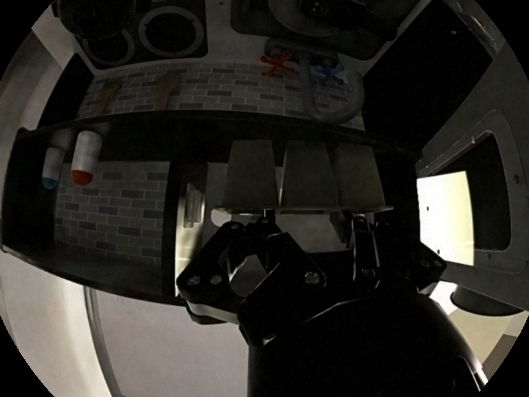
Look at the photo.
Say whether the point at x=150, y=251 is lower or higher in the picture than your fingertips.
The point at x=150, y=251 is lower in the picture.
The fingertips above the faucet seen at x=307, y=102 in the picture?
No.
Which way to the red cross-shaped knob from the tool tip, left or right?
The answer is left.
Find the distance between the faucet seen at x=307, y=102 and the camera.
The faucet sits about 246 mm away.
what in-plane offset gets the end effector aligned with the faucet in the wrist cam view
25 mm right and 98 mm up should do it.
